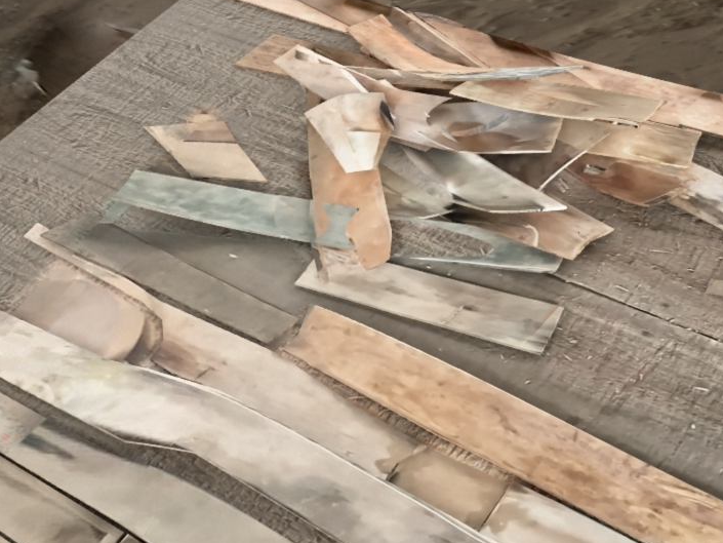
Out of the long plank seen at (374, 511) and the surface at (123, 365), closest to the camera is the long plank seen at (374, 511).
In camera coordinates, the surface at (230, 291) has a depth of 1.6 meters.
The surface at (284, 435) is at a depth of 1.4 meters.
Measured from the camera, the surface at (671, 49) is 3.3 meters away.
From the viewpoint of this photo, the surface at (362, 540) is 1.3 meters away.
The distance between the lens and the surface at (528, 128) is 1.7 meters.
